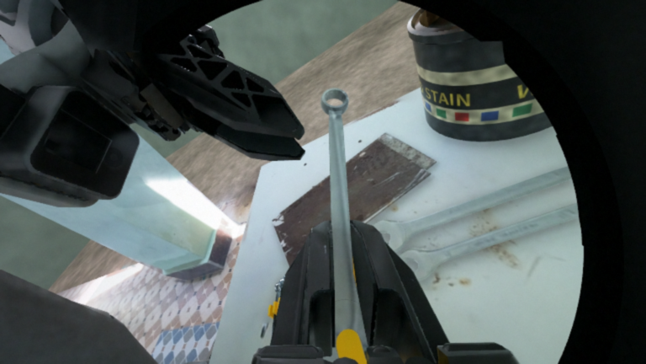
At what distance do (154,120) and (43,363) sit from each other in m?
0.18

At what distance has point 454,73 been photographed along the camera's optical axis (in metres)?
0.19

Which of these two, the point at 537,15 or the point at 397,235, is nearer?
the point at 537,15

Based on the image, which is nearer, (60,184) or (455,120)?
(60,184)

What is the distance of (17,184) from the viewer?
0.270ft

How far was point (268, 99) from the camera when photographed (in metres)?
0.10

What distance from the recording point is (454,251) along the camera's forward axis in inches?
6.79

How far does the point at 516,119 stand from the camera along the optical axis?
0.20 metres

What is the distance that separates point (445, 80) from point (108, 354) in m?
0.39

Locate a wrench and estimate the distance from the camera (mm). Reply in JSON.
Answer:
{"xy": [412, 227], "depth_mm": 200}

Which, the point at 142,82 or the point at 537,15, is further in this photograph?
the point at 142,82

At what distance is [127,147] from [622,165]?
165 mm

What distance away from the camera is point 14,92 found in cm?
8.1

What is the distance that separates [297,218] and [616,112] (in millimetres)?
280

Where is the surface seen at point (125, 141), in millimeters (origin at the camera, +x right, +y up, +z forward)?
(-109, 23, 115)

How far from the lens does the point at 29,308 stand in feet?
0.47

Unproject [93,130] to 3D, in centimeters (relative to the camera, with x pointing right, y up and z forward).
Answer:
(-10.9, 2.5, 9.9)

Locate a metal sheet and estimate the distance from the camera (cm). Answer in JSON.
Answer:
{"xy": [402, 147], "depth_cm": 27.8}

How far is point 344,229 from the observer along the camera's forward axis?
100 mm
